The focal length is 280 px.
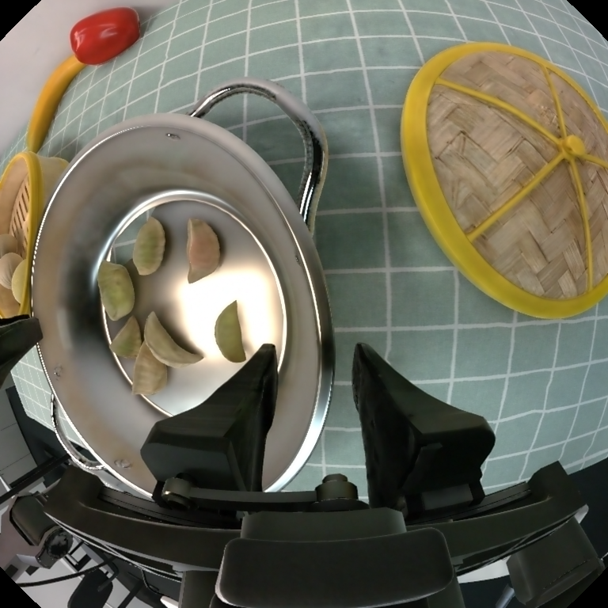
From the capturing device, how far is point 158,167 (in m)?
0.172

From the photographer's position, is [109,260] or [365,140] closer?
[365,140]

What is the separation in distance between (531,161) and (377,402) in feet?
0.544

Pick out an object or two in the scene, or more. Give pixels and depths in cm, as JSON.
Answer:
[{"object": "bamboo steamer lid", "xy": [489, 138], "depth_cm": 12.0}, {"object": "green dumpling", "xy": [111, 286], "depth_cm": 19.6}, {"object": "red bell pepper", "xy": [128, 43], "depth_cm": 17.8}, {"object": "white dumpling", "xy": [164, 351], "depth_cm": 19.4}, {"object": "yellow banana", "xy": [37, 143], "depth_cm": 22.5}]

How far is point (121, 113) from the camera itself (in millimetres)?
199

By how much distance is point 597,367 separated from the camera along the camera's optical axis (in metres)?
0.140

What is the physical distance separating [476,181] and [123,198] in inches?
10.50

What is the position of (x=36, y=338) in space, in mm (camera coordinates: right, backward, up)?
(-237, -163, -31)

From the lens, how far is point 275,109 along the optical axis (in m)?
0.170

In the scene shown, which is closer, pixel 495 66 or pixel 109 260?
pixel 495 66

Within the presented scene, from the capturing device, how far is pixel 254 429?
3.06 inches

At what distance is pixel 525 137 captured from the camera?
10.9cm

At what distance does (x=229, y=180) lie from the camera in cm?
16.5

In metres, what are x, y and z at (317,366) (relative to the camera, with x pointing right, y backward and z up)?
(0.006, -0.117, -0.027)

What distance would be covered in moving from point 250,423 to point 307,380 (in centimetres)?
10.0

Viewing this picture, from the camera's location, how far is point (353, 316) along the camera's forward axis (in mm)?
182

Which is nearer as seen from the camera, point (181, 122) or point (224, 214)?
point (181, 122)

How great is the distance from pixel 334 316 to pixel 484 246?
0.108 m
